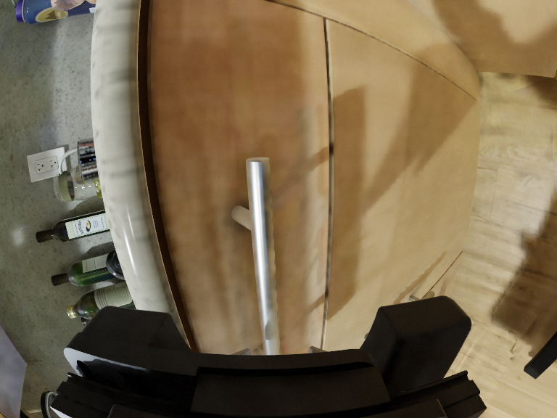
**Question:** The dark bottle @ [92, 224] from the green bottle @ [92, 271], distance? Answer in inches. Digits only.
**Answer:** 4.9

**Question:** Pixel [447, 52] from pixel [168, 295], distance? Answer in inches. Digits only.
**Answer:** 19.1

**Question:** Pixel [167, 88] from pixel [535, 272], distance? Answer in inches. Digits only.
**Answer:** 37.6

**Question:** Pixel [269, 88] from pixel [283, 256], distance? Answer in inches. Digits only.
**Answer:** 4.7

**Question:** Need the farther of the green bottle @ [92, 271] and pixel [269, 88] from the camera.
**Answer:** green bottle @ [92, 271]

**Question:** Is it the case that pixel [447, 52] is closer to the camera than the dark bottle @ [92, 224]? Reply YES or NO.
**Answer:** YES.

